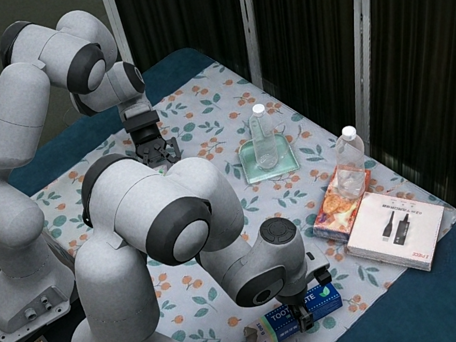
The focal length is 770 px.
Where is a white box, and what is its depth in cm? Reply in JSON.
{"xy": [403, 244], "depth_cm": 177.8}
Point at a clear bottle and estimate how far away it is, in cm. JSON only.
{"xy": [263, 134], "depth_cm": 188.7}
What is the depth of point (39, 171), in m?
2.075
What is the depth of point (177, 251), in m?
1.064
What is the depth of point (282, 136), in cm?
205.0
